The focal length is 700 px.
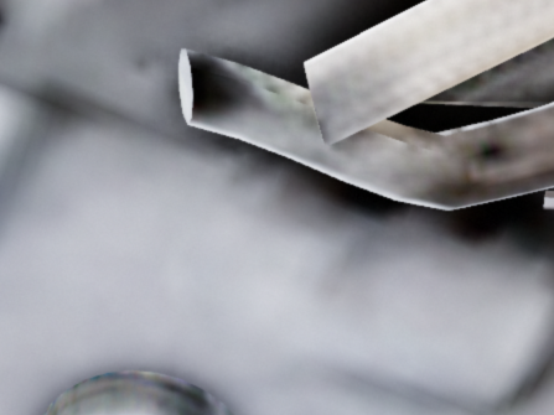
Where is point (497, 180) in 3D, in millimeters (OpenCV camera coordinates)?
(23, -3, 74)

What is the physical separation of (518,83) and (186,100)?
3.7 cm

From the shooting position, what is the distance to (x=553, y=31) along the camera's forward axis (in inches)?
2.71

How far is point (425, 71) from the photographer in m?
0.068

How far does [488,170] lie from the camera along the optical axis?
0.074 meters

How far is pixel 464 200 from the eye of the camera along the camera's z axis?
0.076 m

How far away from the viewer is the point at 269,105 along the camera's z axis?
0.238 feet

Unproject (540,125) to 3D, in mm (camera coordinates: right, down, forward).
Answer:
(27, -8, 73)

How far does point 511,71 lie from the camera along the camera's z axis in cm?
8.1

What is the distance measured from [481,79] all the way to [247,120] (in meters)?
0.028

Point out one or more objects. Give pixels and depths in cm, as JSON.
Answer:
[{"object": "bent rod", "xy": [528, 140], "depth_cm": 7.2}]

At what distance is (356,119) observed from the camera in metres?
0.070

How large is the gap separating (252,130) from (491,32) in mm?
25

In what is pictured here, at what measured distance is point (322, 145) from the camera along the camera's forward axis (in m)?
0.074
